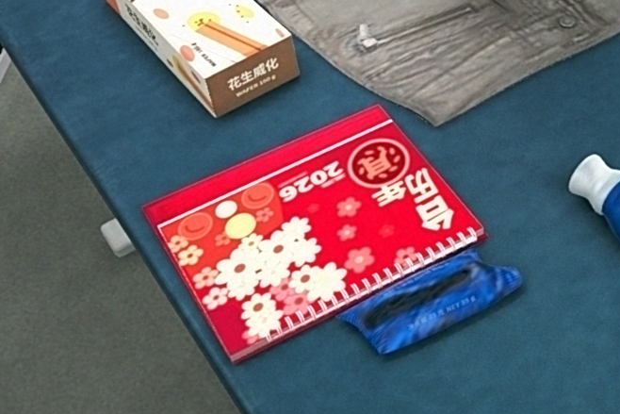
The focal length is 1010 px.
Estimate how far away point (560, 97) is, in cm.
84.5
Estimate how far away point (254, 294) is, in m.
0.731
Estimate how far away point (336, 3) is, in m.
0.953
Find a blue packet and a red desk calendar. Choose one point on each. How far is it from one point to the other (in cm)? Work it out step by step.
Blue packet: at (448, 300), depth: about 70.3 cm
Red desk calendar: at (335, 253), depth: about 74.8 cm
Offset in the image plane: about 8.6 cm
Depth offset = 74.8 - 70.3 = 4.5 cm
Distance = sqrt(offset in the image plane^2 + depth offset^2) = sqrt(8.6^2 + 4.5^2) = 9.7 cm
